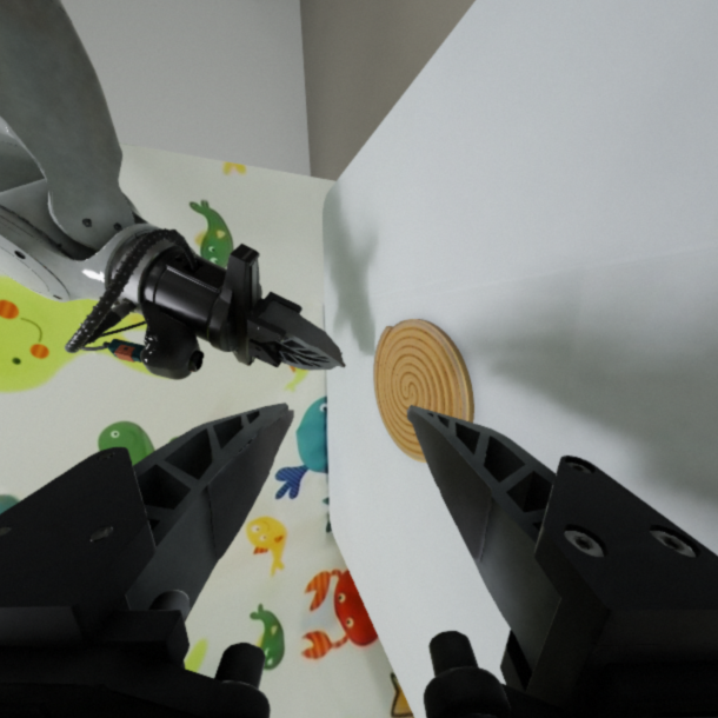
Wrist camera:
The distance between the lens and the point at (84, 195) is 197 mm.
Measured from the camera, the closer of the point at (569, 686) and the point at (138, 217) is the point at (569, 686).
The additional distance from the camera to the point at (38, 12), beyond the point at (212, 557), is 116 mm.
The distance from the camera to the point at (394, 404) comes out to 232 mm.
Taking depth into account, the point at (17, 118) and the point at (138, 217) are 75 mm apart.
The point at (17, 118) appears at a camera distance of 171 mm.
